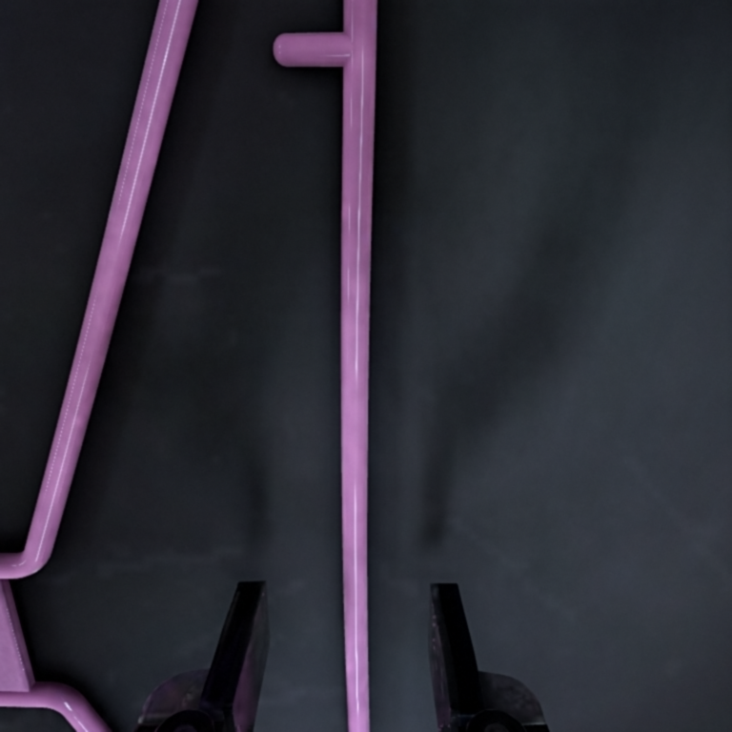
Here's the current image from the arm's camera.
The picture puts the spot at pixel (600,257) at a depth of 133 millimeters.
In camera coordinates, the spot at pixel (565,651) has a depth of 176 millimeters.
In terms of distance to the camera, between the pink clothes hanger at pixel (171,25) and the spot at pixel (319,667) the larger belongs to the spot at pixel (319,667).
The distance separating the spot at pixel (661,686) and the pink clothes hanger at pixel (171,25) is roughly 232 millimeters.
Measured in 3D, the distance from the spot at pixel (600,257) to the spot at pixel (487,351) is 35 millimeters.
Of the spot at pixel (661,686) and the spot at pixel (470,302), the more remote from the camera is the spot at pixel (661,686).
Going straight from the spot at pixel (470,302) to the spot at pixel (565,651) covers 120 millimeters.
